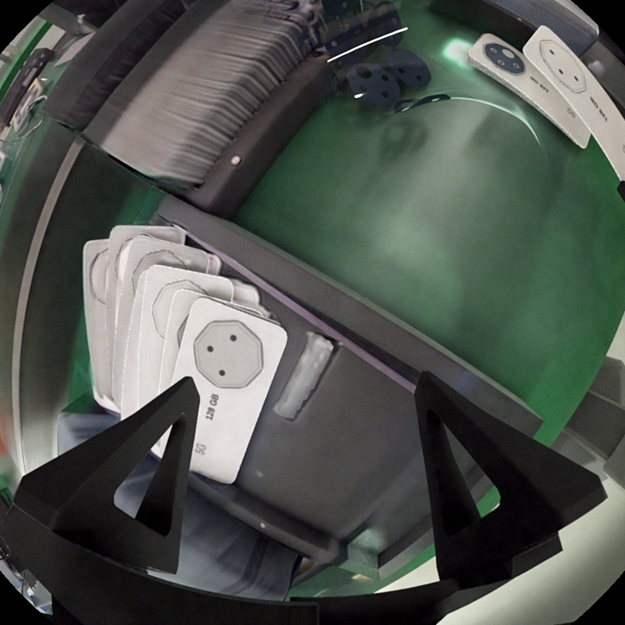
The spot at pixel (260, 79) is at a depth of 16.4cm.
The spot at pixel (310, 296) is at a depth of 18.2cm.
The spot at pixel (367, 430) is at a depth of 20.0cm.
The spot at pixel (195, 334) is at a depth of 19.8cm.
The spot at pixel (196, 359) is at a depth of 20.0cm.
The spot at pixel (251, 399) is at a depth of 20.9cm.
